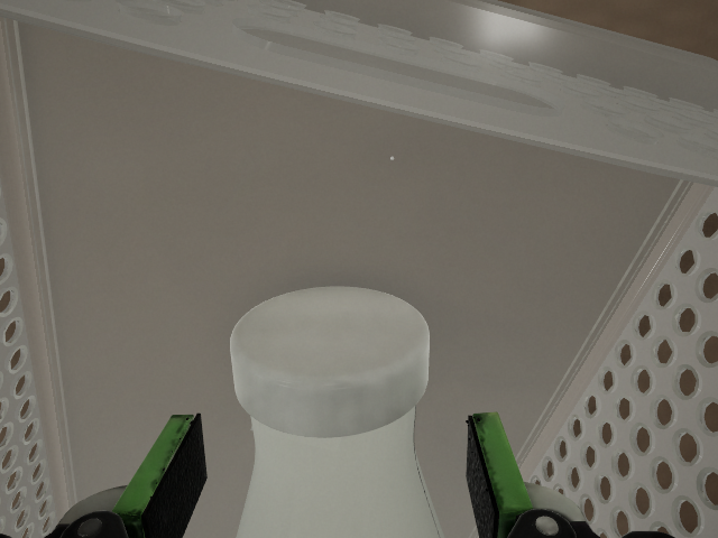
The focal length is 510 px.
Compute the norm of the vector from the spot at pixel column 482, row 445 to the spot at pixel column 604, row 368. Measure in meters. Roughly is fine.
Around 0.07 meters.
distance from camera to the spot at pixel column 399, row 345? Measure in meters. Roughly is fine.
It's about 0.13 meters away.
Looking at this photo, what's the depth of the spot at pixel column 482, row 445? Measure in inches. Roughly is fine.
It's roughly 5 inches from the lens.
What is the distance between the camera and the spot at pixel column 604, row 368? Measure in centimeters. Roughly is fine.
The spot at pixel column 604, row 368 sits about 17 centimeters away.
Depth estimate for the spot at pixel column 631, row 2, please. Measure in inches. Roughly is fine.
Around 5 inches.
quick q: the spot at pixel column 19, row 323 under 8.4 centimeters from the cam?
no
